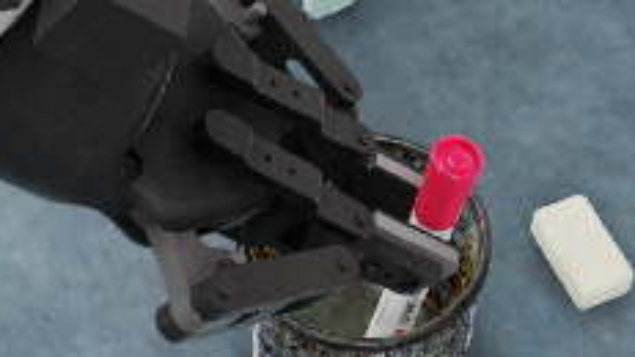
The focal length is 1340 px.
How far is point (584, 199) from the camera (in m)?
0.58
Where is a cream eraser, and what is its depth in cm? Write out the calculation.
Pixel: (575, 223)
Edge pixels: (552, 204), (611, 299)
Size in the image = sqrt((611 - 552)^2 + (299 - 204)^2) = 112 px
True size: about 4.6 cm
Distance from the camera = focal length * true size / size in the image = 1340 * 4.6 / 112 = 55.0 cm
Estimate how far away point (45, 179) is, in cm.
35.7
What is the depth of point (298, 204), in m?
0.39
